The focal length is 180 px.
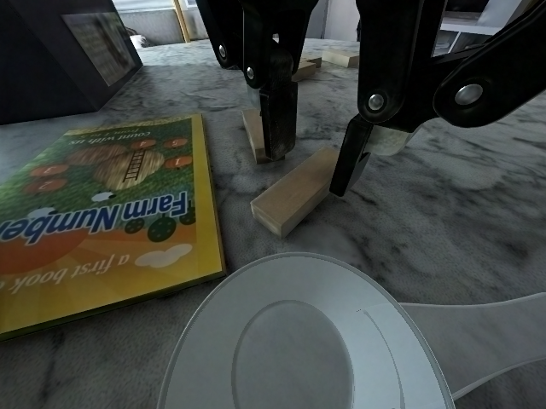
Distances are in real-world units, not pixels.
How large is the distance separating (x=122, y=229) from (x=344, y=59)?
1.324 ft

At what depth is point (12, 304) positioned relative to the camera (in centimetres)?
7.1

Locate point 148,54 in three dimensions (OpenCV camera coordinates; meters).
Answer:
(-0.338, -0.405, 0.482)

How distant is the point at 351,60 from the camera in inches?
12.19

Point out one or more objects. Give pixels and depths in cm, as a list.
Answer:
- wooden block (292,202): 9.9 cm

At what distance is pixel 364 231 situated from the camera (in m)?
0.103

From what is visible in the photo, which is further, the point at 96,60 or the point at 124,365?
the point at 96,60

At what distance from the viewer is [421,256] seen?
0.301 feet

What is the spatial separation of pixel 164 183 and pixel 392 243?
14.8 cm

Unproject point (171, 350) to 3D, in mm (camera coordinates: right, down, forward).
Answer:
(-41, 59, 72)

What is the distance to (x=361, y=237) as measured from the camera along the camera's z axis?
0.330 ft

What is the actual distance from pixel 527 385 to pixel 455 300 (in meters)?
0.027

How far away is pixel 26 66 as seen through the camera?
191mm

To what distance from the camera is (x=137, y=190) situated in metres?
0.120

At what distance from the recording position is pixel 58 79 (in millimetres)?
204

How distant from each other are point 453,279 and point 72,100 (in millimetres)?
397

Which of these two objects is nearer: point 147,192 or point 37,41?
point 147,192

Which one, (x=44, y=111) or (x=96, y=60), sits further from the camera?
(x=96, y=60)
